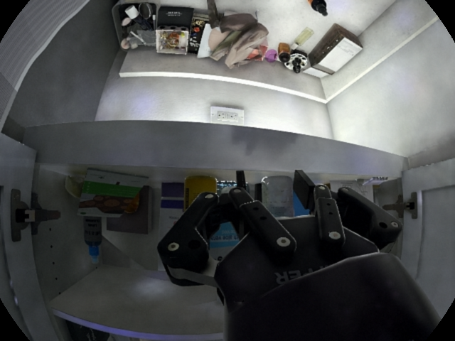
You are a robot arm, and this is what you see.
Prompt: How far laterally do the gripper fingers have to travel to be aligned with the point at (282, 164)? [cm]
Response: right 3.0 centimeters

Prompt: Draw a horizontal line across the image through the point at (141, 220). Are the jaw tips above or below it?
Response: above

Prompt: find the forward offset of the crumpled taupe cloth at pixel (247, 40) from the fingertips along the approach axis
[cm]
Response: about 33.7 centimeters

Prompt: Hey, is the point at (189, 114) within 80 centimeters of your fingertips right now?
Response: yes

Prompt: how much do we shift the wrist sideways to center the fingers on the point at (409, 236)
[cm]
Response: right 40.5 centimeters

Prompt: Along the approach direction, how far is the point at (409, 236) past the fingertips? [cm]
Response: about 2.8 centimeters

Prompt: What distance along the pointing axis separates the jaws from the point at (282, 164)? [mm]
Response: about 56 millimeters

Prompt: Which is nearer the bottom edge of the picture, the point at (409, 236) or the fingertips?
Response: the point at (409, 236)

